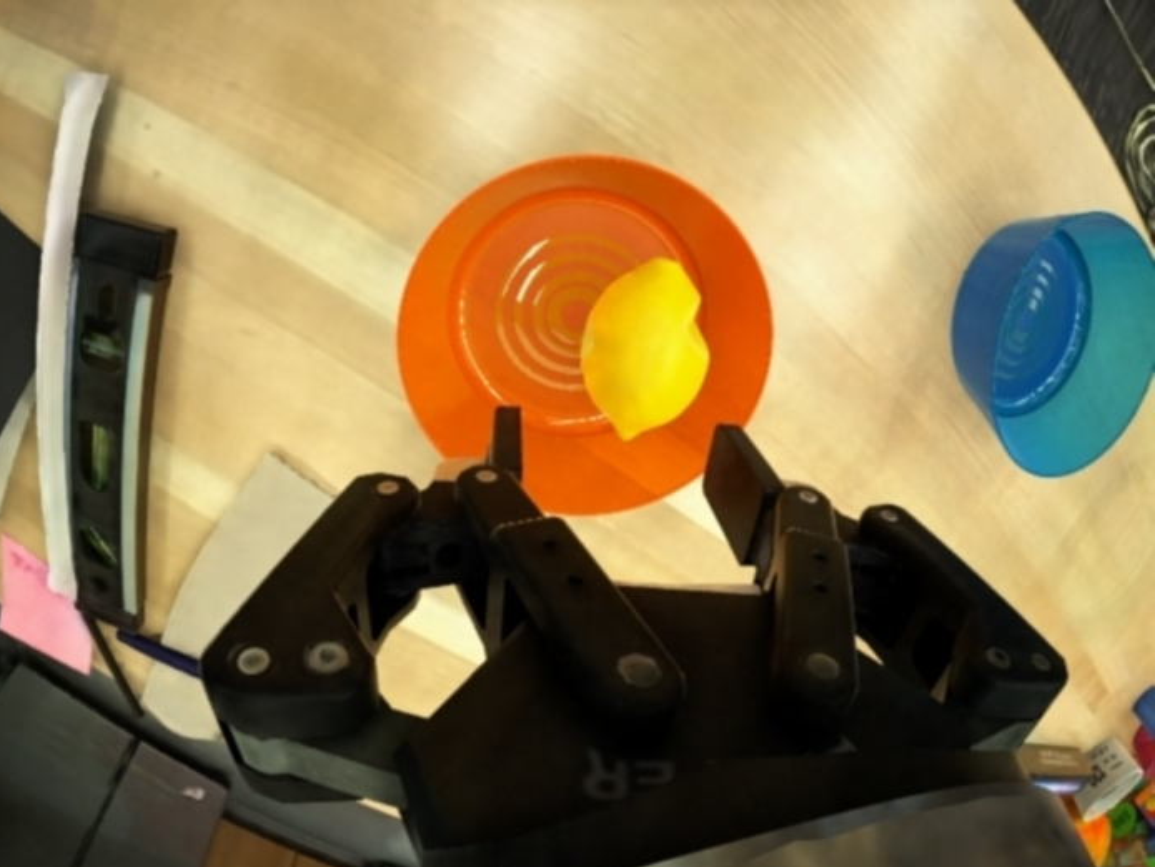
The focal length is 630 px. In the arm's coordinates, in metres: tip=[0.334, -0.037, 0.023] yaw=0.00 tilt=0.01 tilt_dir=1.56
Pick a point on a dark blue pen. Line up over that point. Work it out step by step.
Dark blue pen: at (147, 648)
Spot straight below the gripper: (596, 383)
Error right in the image ≈ -0.227 m
Error up in the image ≈ -0.176 m
Image right, in the arm's axes = (cos(yaw), sin(yaw)) = (cos(0.00), sin(0.00)) = (1.000, 0.000)
Image up, in the arm's axes = (-sin(yaw), cos(yaw)) = (0.000, 1.000)
Move = error right × image right + error up × image up = -0.227 × (1.000, 0.000) + (-0.176) × (0.000, 1.000) = (-0.227, -0.176) m
Goal = tip + move = (0.334, -0.037) + (-0.227, -0.176) = (0.107, -0.213) m
Distance to move = √((-0.227)² + (-0.176)²) = 0.287 m
Lined up before moving (within 0.02 m)? 0.287 ≥ 0.02, so no
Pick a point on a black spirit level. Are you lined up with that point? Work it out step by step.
Black spirit level: at (107, 558)
Spot straight below the gripper: (596, 383)
Error right in the image ≈ -0.231 m
Error up in the image ≈ -0.111 m
Image right, in the arm's axes = (cos(yaw), sin(yaw)) = (cos(0.00), sin(0.00)) = (1.000, 0.000)
Image up, in the arm's axes = (-sin(yaw), cos(yaw)) = (0.000, 1.000)
Move = error right × image right + error up × image up = -0.231 × (1.000, 0.000) + (-0.111) × (0.000, 1.000) = (-0.231, -0.111) m
Goal = tip + move = (0.334, -0.037) + (-0.231, -0.111) = (0.103, -0.148) m
Distance to move = √((-0.231)² + (-0.111)²) = 0.256 m
Lined up (within 0.02 m)? 0.256 ≥ 0.02, so no
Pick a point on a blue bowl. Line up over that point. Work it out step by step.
Blue bowl: at (1057, 315)
Spot straight below the gripper: (596, 383)
Error right in the image ≈ 0.232 m
Error up in the image ≈ 0.052 m
Image right, in the arm's axes = (cos(yaw), sin(yaw)) = (cos(0.00), sin(0.00)) = (1.000, 0.000)
Image up, in the arm's axes = (-sin(yaw), cos(yaw)) = (0.000, 1.000)
Move = error right × image right + error up × image up = 0.232 × (1.000, 0.000) + 0.052 × (0.000, 1.000) = (0.232, 0.052) m
Goal = tip + move = (0.334, -0.037) + (0.232, 0.052) = (0.566, 0.015) m
Distance to move = √(0.232² + 0.052²) = 0.238 m
Lined up before moving (within 0.02 m)? 0.238 ≥ 0.02, so no
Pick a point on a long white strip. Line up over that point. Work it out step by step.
Long white strip: at (49, 363)
Spot straight below the gripper: (596, 383)
Error right in the image ≈ -0.230 m
Error up in the image ≈ -0.003 m
Image right, in the arm's axes = (cos(yaw), sin(yaw)) = (cos(0.00), sin(0.00)) = (1.000, 0.000)
Image up, in the arm's axes = (-sin(yaw), cos(yaw)) = (0.000, 1.000)
Move = error right × image right + error up × image up = -0.230 × (1.000, 0.000) + (-0.003) × (0.000, 1.000) = (-0.230, -0.003) m
Goal = tip + move = (0.334, -0.037) + (-0.230, -0.003) = (0.104, -0.040) m
Distance to move = √((-0.230)² + (-0.003)²) = 0.230 m
Lined up before moving (within 0.02 m)? 0.230 ≥ 0.02, so no
